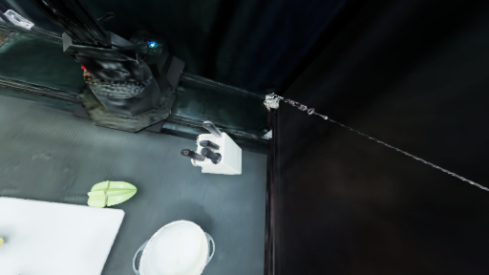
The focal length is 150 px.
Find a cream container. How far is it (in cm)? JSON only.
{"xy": [165, 257], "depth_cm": 32.2}
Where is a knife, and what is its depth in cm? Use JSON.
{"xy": [190, 154], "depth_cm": 27.0}
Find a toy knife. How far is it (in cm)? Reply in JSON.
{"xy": [211, 126], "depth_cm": 28.1}
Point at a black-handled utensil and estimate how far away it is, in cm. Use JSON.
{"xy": [206, 152], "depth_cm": 25.7}
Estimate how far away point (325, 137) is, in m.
0.30
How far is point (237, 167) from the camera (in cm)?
38.9
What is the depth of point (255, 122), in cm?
52.9
